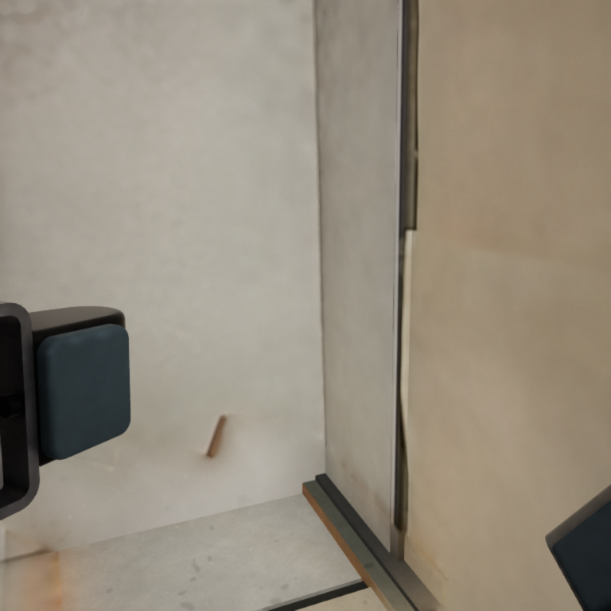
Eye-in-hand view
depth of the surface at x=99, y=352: 108 millimetres
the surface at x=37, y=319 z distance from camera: 109 millimetres
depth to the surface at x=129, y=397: 116 millimetres
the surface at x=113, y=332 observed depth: 110 millimetres
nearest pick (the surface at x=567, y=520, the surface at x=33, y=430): The surface at x=33, y=430
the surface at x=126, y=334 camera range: 113 millimetres
